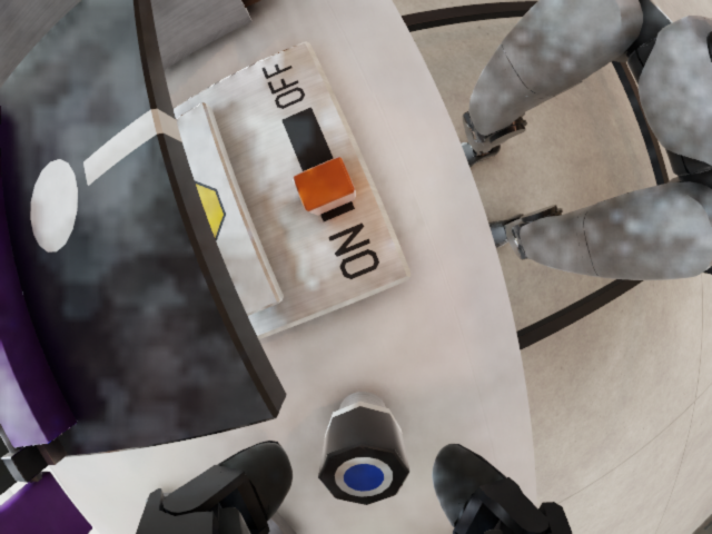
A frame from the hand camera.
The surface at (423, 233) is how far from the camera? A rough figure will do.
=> ~14 centimetres
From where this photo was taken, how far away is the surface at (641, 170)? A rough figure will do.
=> ~83 centimetres
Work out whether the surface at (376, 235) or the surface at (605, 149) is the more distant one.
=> the surface at (605, 149)
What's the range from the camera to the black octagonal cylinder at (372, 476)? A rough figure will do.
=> ~9 centimetres
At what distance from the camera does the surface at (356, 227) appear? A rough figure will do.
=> ~11 centimetres
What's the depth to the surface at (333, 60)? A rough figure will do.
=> ~13 centimetres
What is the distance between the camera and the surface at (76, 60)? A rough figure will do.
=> ~4 centimetres
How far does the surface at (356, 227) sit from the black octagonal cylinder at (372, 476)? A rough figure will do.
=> ~9 centimetres
